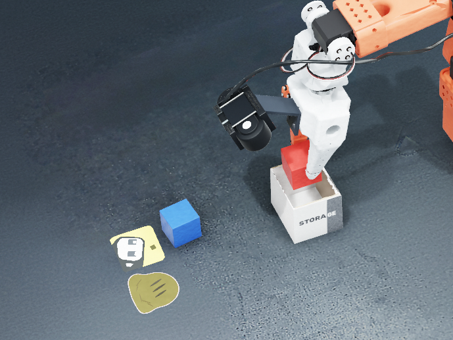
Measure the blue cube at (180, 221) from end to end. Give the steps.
Real span ≈ 4.0 cm
Edges: (172, 204), (189, 241)
Span in pixels = sqrt((189 - 172)^2 + (241 - 204)^2) = 41 px
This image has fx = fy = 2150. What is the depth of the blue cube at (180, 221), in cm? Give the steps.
Distance from the camera = focal length * real span / span in pixels = 2150 * 4.0 / 41 = 209.8 cm
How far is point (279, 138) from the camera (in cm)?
218.1
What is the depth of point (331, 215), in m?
2.077
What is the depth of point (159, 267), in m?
2.081
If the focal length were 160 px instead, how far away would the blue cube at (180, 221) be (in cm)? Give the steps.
Distance from the camera = focal length * real span / span in pixels = 160 * 4.0 / 41 = 15.6 cm
